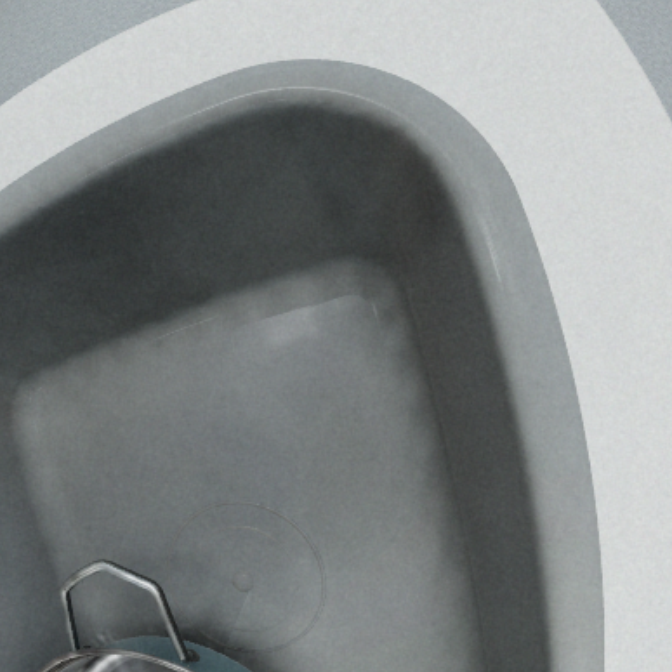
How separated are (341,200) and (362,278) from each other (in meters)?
0.04

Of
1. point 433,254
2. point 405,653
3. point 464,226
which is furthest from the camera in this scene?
point 405,653

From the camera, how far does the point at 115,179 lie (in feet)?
0.29

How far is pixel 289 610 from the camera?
0.13 meters

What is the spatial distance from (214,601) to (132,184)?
13.1 cm

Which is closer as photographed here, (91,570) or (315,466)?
(91,570)

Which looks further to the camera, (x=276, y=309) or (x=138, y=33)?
(x=276, y=309)

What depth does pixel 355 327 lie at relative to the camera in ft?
0.47

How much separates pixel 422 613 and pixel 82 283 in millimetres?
145

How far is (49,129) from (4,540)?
12.8 centimetres

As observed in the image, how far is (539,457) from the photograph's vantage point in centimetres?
6.8

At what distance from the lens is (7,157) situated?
0.306ft

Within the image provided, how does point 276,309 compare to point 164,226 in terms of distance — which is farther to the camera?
point 276,309

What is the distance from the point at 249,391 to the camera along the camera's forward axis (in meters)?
0.14

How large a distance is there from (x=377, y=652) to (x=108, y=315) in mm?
141

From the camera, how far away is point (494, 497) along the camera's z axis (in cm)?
8.9

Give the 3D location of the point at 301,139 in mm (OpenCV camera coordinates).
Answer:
(-7, -42, 92)

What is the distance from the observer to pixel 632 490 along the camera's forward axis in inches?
2.79

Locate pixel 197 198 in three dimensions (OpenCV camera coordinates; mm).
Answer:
(-31, -33, 101)

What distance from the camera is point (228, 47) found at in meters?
0.09

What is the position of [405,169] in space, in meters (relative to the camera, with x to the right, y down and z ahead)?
(0.013, -0.033, 0.087)

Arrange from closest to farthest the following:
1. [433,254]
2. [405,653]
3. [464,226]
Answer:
[464,226], [433,254], [405,653]

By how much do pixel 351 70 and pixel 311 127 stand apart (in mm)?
14
